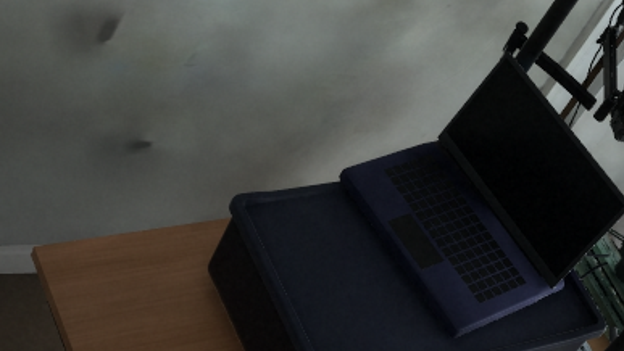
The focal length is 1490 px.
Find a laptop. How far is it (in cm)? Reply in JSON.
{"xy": [482, 210], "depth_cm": 267.0}
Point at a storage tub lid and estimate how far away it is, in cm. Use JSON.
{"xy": [337, 293], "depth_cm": 244.3}
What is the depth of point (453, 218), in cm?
262.5
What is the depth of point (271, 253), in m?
2.443
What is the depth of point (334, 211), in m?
2.565
